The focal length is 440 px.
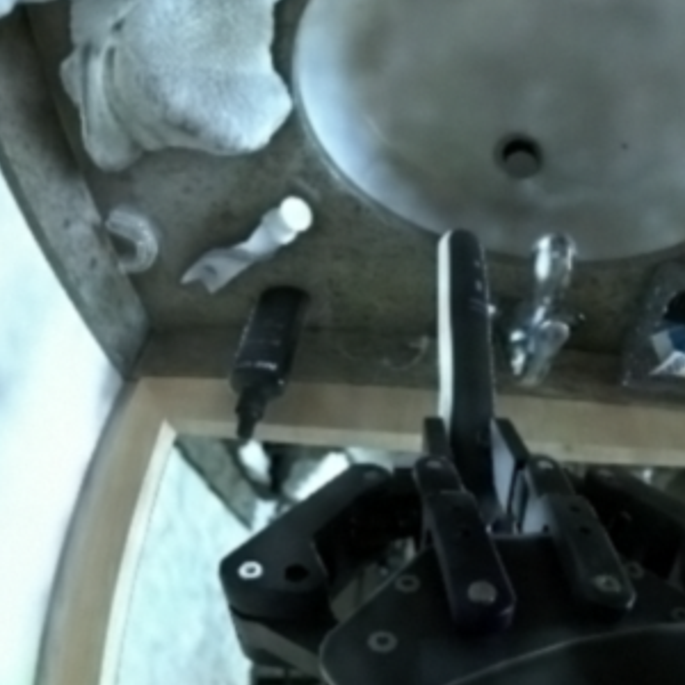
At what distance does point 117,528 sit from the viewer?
36.8cm

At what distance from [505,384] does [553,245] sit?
181 mm

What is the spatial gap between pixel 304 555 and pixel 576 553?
2.23 inches

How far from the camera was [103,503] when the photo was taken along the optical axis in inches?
15.25

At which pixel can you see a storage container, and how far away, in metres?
[665,291], 0.332 metres

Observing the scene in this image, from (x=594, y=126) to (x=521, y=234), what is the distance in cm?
15.9

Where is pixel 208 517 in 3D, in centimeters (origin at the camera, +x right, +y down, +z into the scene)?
(-13.1, 15.8, 38.5)

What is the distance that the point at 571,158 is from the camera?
442mm

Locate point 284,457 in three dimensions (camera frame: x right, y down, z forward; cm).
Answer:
(-5.8, 11.0, 42.0)

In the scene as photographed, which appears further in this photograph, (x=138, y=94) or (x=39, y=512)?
(x=39, y=512)

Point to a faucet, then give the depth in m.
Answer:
(542, 286), 0.322 m

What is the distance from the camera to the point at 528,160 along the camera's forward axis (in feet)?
1.49

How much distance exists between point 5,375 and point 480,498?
397 millimetres

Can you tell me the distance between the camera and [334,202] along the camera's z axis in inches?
15.28

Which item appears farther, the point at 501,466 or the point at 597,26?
the point at 597,26

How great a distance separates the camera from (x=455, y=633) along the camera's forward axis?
6.3 cm

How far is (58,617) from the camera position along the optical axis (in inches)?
12.56

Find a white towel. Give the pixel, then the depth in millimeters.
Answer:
[202,67], 257 millimeters

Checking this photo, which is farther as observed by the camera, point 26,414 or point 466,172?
point 466,172

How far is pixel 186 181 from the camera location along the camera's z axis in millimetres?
386
